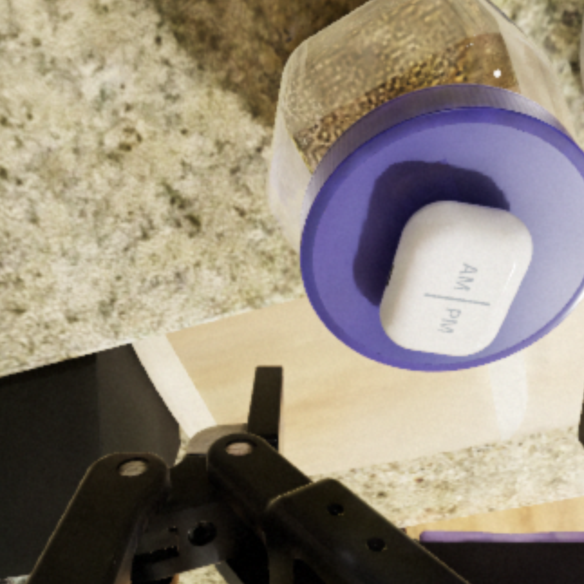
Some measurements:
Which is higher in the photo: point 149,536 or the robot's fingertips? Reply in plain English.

The robot's fingertips are higher in the photo.

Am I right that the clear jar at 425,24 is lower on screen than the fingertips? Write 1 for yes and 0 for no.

0.

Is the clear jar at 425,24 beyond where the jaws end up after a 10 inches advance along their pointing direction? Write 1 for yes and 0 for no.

0

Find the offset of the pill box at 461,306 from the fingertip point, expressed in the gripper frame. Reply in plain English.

The fingertips will meet the pill box at 461,306 after a gripper-frame move of 0.8 inches to the right, 0.2 inches up and 2.0 inches forward.

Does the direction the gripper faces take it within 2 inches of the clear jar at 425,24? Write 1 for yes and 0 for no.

0

